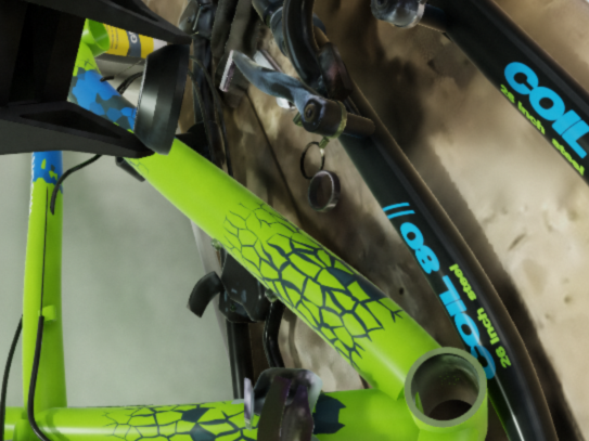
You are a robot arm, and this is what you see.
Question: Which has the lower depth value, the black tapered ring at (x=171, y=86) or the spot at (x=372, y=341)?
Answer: the black tapered ring at (x=171, y=86)

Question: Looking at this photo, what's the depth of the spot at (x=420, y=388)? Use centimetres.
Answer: roughly 29.7 centimetres

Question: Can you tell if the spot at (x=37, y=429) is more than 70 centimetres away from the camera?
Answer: no

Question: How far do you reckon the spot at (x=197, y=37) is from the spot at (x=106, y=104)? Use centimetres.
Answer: roughly 16.2 centimetres

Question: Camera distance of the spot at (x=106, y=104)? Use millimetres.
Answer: roughly 521 millimetres

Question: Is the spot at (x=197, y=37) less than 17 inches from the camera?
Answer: no

